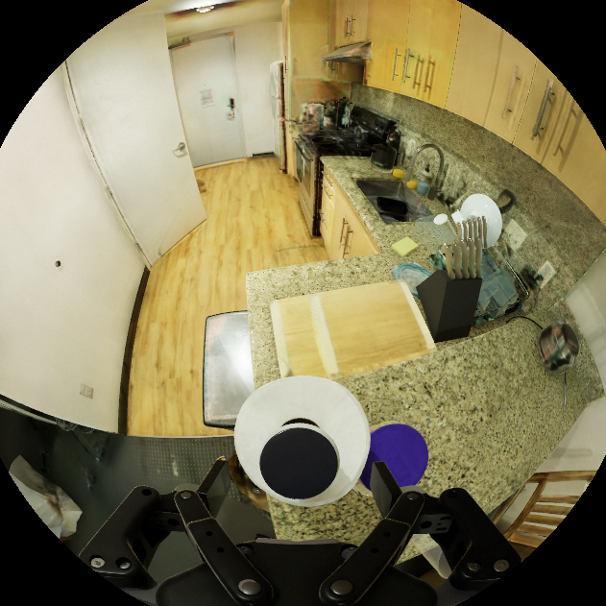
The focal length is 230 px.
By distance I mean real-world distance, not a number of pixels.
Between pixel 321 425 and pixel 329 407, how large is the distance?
0.068 ft

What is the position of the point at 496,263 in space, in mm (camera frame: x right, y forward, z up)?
(966, 874, 195)

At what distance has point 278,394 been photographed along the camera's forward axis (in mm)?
225

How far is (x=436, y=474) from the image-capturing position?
0.365m

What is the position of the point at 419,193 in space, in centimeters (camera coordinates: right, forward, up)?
(72.7, 123.0, 68.4)

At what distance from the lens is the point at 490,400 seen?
0.449 m

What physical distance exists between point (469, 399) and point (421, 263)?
0.587 m

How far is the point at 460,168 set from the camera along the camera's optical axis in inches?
36.89

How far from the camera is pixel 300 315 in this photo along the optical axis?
2.335 ft

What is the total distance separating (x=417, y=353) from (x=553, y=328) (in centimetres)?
53.7

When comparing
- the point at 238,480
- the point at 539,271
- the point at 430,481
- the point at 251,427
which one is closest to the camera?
the point at 251,427

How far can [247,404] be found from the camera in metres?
0.219

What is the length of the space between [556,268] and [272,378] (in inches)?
45.62

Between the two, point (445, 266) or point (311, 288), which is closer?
point (311, 288)

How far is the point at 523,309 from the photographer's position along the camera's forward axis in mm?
739

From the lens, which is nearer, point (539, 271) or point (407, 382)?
point (407, 382)

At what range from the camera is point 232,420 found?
0.722m
